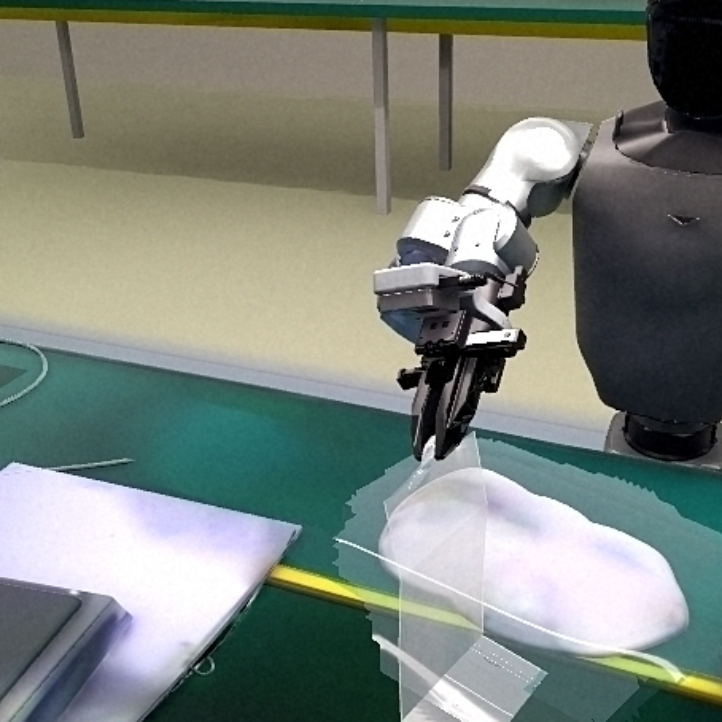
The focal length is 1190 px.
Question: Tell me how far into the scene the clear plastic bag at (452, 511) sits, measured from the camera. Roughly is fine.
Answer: 84 centimeters

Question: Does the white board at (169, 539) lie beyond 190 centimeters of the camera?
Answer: no

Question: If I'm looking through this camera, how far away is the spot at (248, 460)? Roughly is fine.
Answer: 123 centimeters

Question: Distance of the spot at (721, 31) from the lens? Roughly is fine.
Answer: 97 centimeters

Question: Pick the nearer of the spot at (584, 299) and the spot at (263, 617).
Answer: the spot at (263, 617)

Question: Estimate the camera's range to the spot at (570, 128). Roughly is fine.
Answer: 112 centimeters

